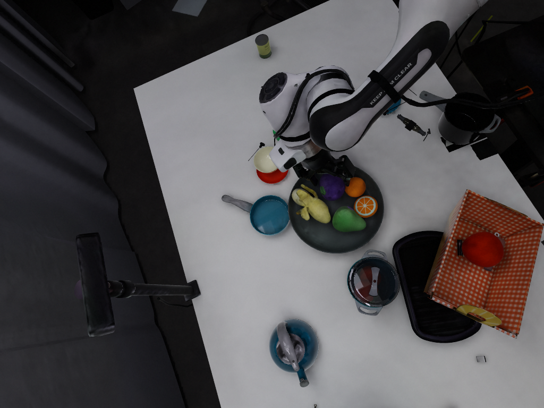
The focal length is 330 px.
Query: From where this photo was taken, how far away is the green pear-shaped toy located at 342,220? Report lengths in mm.
Result: Roughly 824 mm from the viewpoint.
Query: From the camera's point of view, which is nearer: the teal frying pan located at 268,212 or the red toy fruit located at 487,248?
Result: The red toy fruit is closer.
Query: How far back from the lens is the red checkered basket located at 510,282? Report lengths in mm.
Result: That's 714 mm.
Query: Tell me the distance between the pale yellow toy food located at 307,201 and the saucepan lid located at 370,280. Report lengths in mm.
Result: They're about 249 mm apart.
Query: Please tell me whether the spot at pixel 100,145 or the saucepan lid located at 370,280 is farther from the camera.
Result: The farther one is the spot at pixel 100,145.
Query: Depth of the teal toy kettle located at 306,336 from the viewer? Report lengths in mm.
Result: It's about 768 mm away.
